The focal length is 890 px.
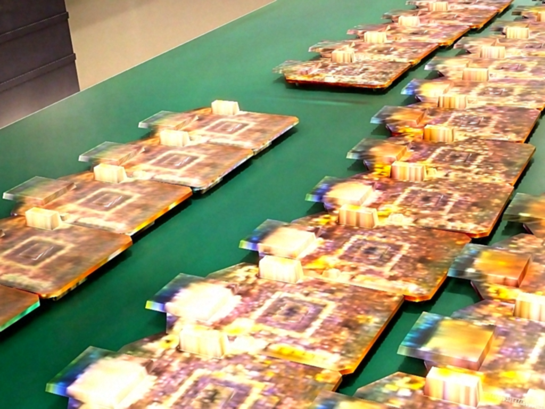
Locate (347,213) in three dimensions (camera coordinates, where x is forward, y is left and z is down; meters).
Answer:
(0.272, -0.023, 0.003)

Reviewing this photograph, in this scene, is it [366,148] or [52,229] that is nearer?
[52,229]

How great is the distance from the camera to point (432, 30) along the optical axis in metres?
0.493

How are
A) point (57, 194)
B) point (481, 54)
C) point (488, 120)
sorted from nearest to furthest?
point (57, 194) < point (488, 120) < point (481, 54)

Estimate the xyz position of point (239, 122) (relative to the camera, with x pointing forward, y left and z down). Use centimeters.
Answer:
(37.2, 1.4, -3.4)

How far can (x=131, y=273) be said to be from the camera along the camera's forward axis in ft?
0.871

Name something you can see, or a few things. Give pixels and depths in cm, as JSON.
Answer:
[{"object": "circuit board", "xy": [488, 123], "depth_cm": 34.6}]

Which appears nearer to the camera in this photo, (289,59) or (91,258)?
(91,258)

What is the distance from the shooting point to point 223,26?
1.860 feet

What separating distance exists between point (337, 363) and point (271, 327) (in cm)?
2.3

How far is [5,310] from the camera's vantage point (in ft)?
0.788

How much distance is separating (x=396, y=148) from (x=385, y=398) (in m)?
0.147

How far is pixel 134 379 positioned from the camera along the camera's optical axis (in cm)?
20.3

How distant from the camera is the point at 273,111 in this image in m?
0.398

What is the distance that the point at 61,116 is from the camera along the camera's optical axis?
416 mm

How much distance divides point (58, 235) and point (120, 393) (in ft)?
0.316

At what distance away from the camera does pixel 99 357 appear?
212mm

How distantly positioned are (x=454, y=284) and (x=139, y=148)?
15.1cm
